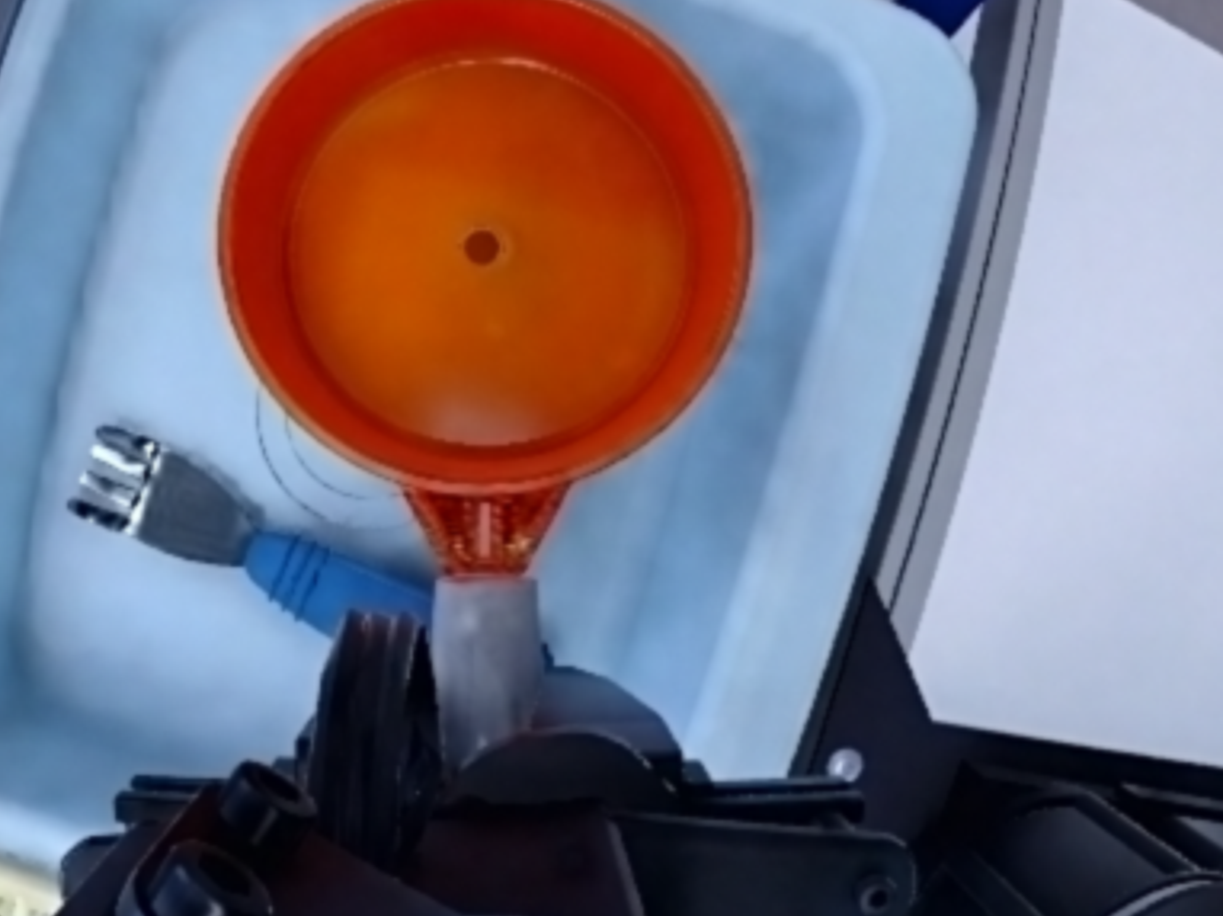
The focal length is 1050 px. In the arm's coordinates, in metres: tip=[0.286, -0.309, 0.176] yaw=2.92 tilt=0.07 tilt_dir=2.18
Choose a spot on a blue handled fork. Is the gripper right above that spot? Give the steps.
Blue handled fork: at (328, 581)
Spot straight below the gripper: (474, 629)
Gap right in the image ≈ -0.036 m
Gap up in the image ≈ 0.012 m
Image right, in the arm's axes = (cos(yaw), sin(yaw)) = (cos(2.92), sin(2.92)) = (-0.976, 0.220)
Image up, in the arm's axes = (-sin(yaw), cos(yaw)) = (-0.220, -0.976)
Move = gap right × image right + gap up × image up = -0.036 × (-0.976, 0.220) + 0.012 × (-0.220, -0.976) = (0.032, -0.020) m
Target = tip + move = (0.286, -0.309) + (0.032, -0.020) = (0.318, -0.329) m
Distance to move = √(0.032² + (-0.020)²) = 0.038 m
Lined up (within 0.02 m)? 0.038 ≥ 0.02, so no
